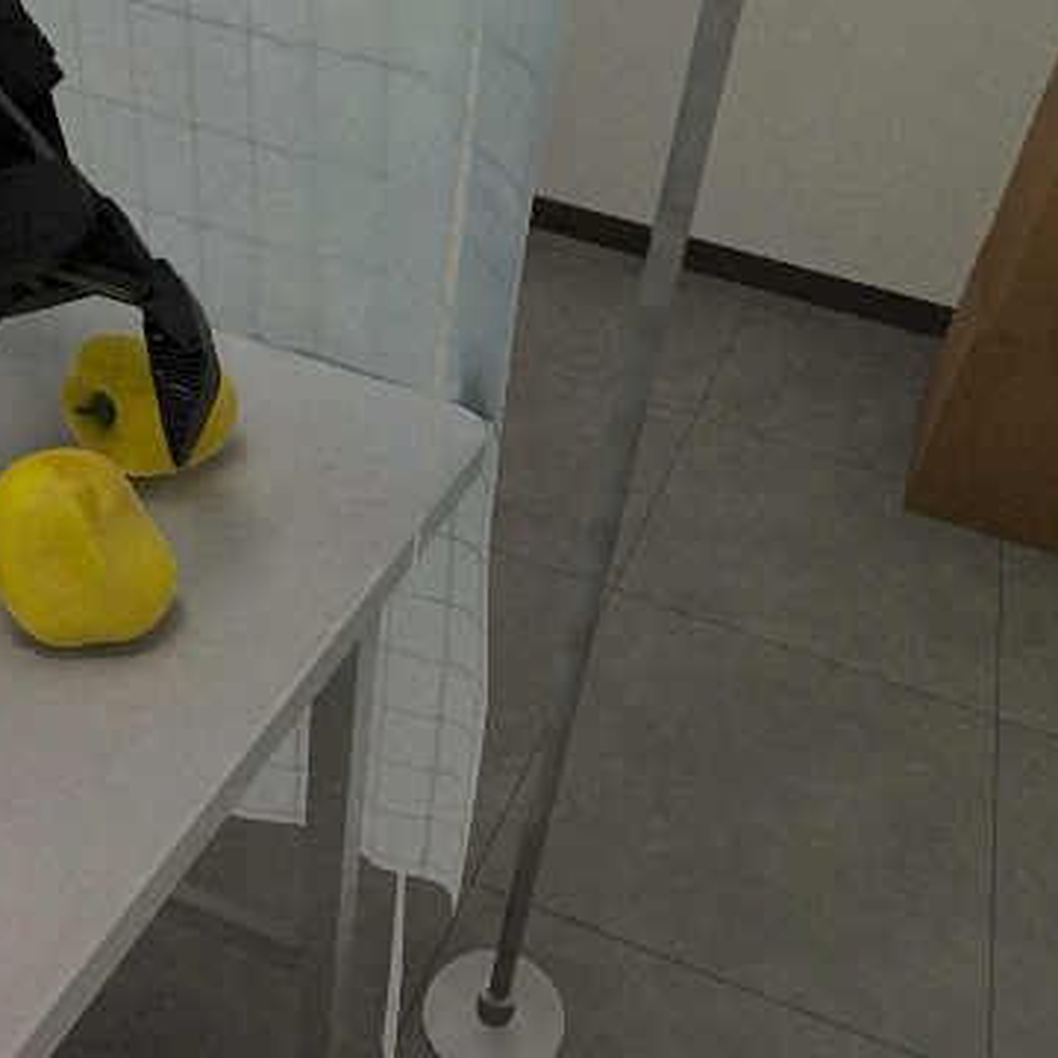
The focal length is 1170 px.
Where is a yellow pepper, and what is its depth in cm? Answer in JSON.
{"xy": [63, 530], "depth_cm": 51.7}
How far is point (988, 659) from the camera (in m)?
1.826
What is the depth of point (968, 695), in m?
1.752
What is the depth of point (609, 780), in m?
1.517
